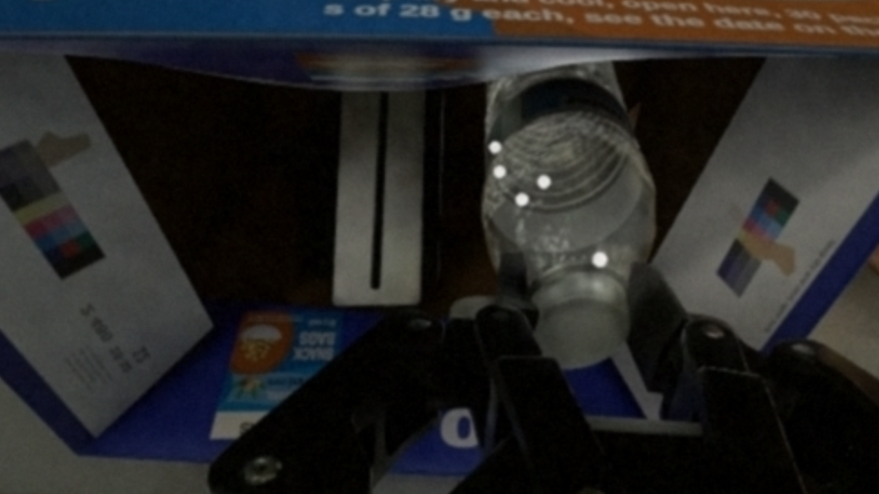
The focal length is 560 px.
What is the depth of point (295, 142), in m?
0.362
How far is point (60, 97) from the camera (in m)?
0.170
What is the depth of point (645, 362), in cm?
14.9
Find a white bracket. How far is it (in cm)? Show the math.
Pixel: (347, 244)
Opposite edges: (338, 197), (422, 198)
Size in the image = sqrt((422 - 338)**2 + (198 - 197)**2) = 84 px
Real size ~ 4.1 cm
Depth = focal length * real size / size in the image = 560 * 4.1 / 84 = 27.3 cm
